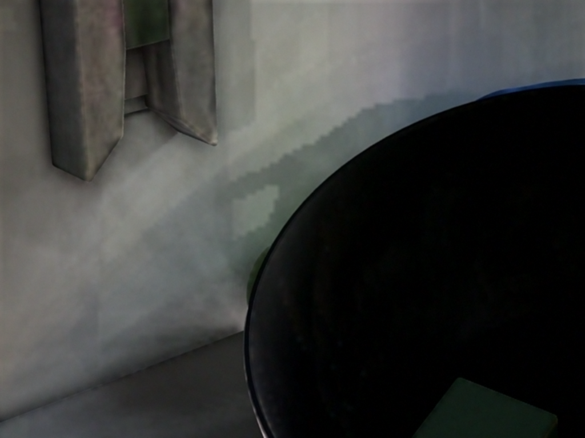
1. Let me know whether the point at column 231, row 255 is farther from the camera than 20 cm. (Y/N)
Y
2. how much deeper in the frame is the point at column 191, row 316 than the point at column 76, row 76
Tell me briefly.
Looks like 7.2 cm.
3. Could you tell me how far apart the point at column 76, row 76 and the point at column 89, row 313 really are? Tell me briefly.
7.9 cm or so.
